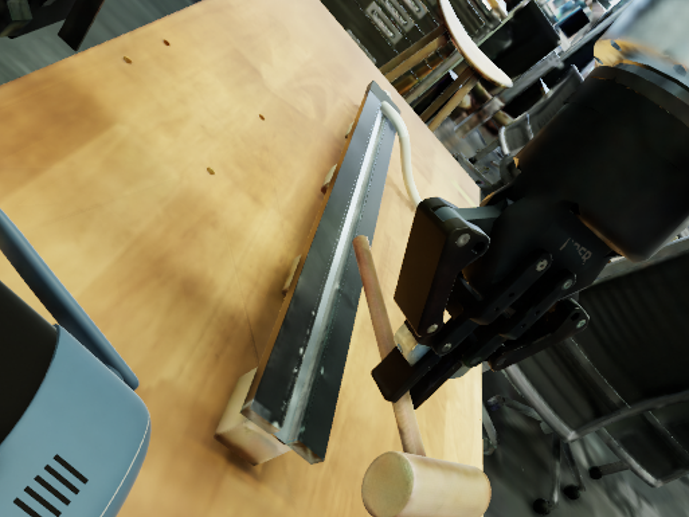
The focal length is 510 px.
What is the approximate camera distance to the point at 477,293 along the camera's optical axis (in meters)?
0.25

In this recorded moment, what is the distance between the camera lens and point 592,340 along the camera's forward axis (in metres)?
1.51

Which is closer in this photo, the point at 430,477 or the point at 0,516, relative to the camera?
the point at 0,516

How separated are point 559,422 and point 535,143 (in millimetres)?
1591

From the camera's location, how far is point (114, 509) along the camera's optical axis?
19.6cm

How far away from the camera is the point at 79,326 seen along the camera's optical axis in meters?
0.24

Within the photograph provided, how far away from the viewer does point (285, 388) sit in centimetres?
35.0

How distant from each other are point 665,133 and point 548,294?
0.265 ft

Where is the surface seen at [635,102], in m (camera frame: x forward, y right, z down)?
(0.206, 0.109, -0.058)

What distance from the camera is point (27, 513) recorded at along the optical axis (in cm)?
16.9

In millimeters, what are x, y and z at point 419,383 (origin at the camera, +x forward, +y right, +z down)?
(274, 40, 68)

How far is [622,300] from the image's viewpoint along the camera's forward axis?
1425 mm

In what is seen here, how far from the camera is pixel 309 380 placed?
14.91 inches

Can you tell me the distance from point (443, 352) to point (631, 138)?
118mm

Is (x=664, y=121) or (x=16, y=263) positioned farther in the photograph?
(x=16, y=263)

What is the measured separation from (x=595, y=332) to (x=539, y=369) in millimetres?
195

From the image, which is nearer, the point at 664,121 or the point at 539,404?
the point at 664,121
